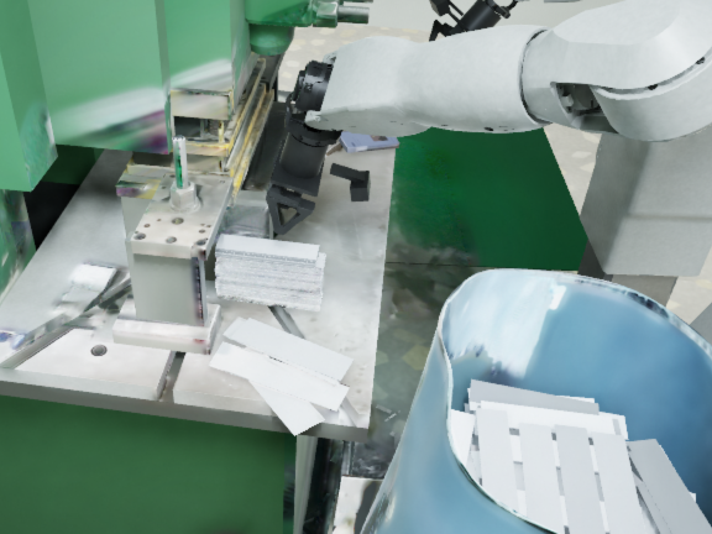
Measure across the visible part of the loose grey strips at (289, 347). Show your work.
True span: about 17.6 cm
Edges: (239, 327), (347, 370)
Apparent span = sqrt((347 - 239)^2 + (370 - 327)^2) = 116 px
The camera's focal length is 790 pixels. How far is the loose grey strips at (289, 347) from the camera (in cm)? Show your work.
Depth = focal length * true span / apparent span = 790 * 17.6 / 116 = 119.9 cm
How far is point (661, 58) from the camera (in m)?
0.625
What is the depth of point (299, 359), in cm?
113.3
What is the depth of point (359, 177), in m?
1.078
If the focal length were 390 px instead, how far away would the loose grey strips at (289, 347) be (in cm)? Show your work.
Depth = focal length * true span / apparent span = 390 * 17.6 / 116 = 59.2 cm
